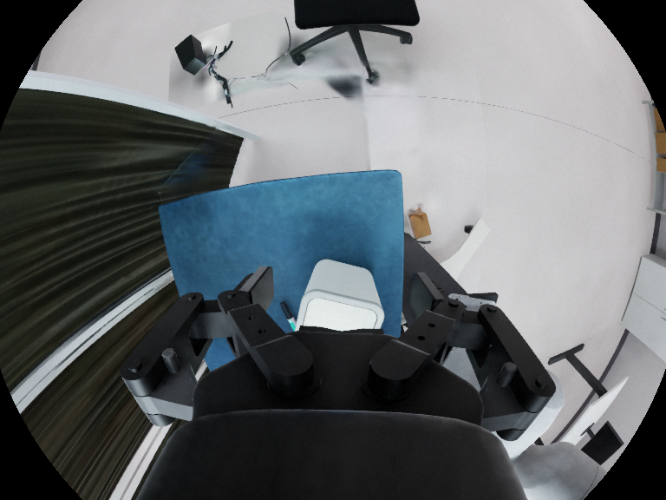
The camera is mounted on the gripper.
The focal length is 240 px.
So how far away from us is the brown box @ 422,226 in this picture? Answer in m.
Its depth is about 1.152 m.
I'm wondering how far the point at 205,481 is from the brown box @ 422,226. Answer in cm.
Looks like 123.4 cm.
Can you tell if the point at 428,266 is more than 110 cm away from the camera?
No
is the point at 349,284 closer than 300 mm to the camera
No
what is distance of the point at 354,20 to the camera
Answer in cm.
Close to 56.0 cm.
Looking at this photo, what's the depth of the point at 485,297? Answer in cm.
Maybe 53.2 cm.
